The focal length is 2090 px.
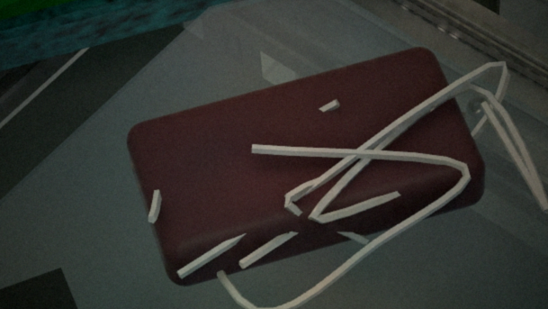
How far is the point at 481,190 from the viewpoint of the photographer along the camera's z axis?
0.814m

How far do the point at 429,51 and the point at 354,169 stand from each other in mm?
68

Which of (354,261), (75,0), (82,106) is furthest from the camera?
(82,106)

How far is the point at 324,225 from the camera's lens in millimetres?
798

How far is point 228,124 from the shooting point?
81.9cm

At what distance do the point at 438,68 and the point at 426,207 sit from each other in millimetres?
67

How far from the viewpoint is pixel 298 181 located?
31.55 inches

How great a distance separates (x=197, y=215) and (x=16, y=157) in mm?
148

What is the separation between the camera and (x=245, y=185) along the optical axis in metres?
0.802

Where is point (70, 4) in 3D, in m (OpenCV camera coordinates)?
(-0.083, -0.061, 0.854)

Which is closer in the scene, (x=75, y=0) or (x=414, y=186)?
(x=414, y=186)

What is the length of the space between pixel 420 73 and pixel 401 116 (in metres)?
0.029

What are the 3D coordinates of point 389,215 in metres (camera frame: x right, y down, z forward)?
(0.044, 0.024, 0.805)

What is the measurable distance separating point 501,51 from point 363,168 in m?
0.110

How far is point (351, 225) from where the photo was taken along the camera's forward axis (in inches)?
31.61

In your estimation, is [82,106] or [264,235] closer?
[264,235]

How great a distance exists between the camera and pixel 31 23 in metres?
0.850

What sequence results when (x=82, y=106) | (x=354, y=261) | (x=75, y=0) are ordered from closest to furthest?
(x=354, y=261) → (x=75, y=0) → (x=82, y=106)

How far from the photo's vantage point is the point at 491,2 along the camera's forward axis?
1.764m

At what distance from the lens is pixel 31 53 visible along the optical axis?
0.883m

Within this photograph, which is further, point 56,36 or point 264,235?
point 56,36

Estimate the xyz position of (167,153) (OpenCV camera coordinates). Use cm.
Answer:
(-4.1, 0.0, 81.3)

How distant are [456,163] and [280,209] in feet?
0.231
